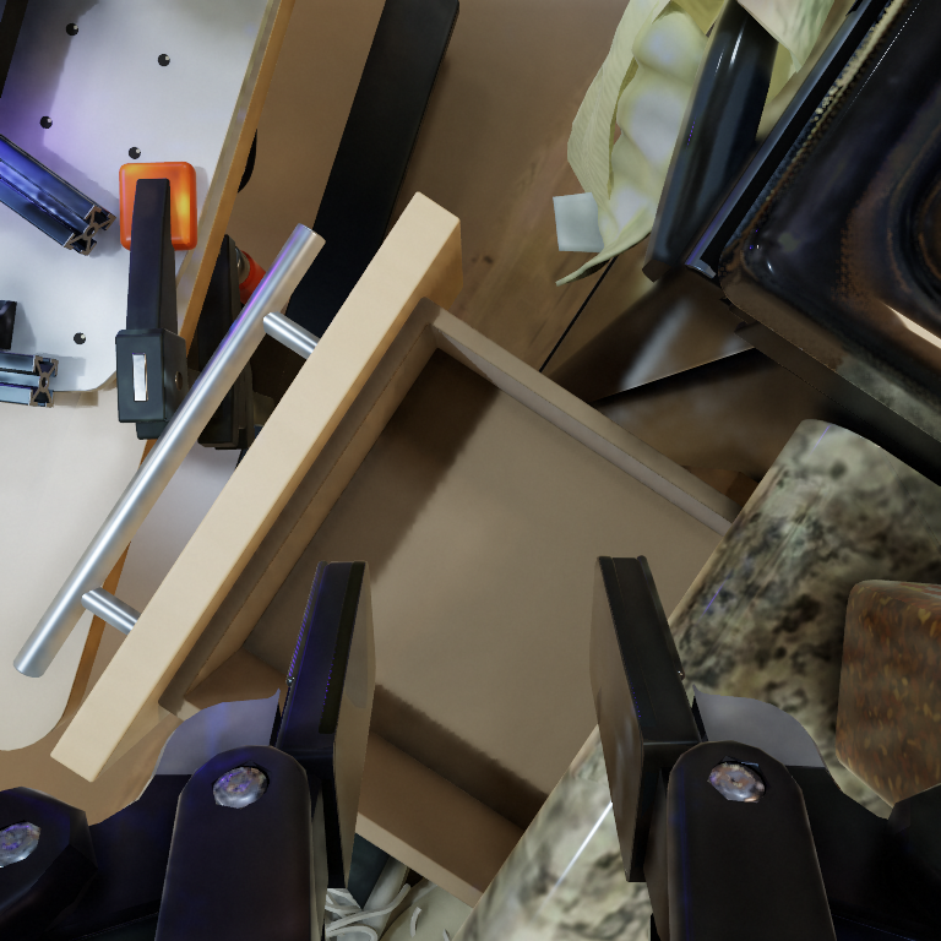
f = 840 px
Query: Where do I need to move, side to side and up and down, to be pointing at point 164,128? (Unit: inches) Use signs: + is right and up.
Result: -5.0, 1.8
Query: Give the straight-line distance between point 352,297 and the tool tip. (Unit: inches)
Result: 7.3
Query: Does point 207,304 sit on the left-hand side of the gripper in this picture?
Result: Yes.
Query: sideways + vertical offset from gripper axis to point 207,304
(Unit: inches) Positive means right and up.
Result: -5.2, -1.5
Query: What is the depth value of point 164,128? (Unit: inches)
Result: 13.6
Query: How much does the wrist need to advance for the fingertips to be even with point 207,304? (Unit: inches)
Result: 12.2
